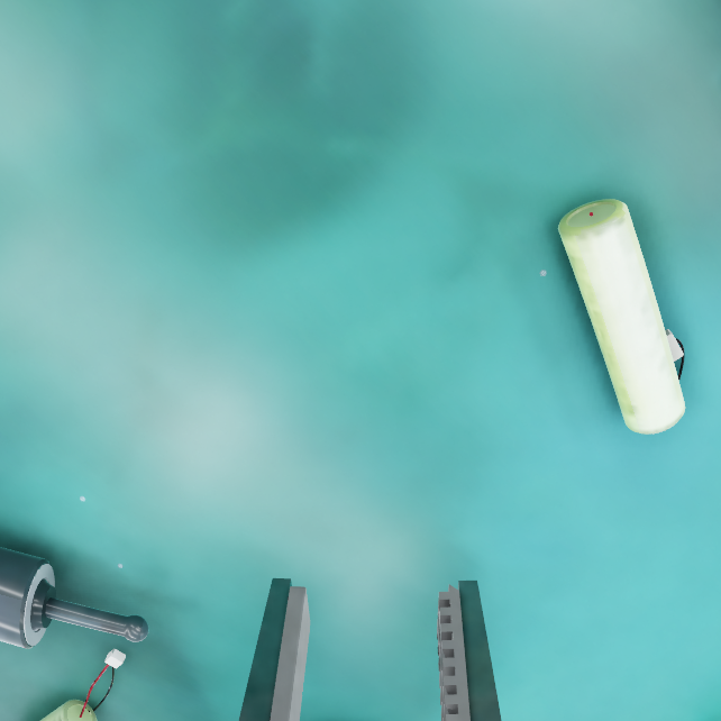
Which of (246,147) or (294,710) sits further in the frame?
(246,147)

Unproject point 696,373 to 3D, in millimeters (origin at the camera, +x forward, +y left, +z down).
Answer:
(160, -79, 4)

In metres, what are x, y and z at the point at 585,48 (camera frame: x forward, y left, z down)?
(0.128, -0.043, -0.060)

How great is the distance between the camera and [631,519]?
0.596 ft

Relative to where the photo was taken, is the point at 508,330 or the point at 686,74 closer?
the point at 686,74

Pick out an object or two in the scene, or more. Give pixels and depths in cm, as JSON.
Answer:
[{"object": "yellow green tube", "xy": [615, 304], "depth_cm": 13.8}]

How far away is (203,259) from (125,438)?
53mm

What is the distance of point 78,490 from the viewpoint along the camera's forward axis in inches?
7.22

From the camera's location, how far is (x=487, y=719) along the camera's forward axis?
107mm

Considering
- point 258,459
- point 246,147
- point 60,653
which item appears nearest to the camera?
point 246,147

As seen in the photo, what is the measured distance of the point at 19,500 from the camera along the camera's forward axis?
18.7 cm

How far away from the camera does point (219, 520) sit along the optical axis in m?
0.19

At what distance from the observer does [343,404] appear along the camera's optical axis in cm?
16.7

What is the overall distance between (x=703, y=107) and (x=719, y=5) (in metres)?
0.02

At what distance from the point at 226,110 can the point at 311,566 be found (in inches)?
4.66

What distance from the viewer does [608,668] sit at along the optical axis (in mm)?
212

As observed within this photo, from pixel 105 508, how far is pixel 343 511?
0.06 metres

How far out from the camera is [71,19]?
0.420 ft
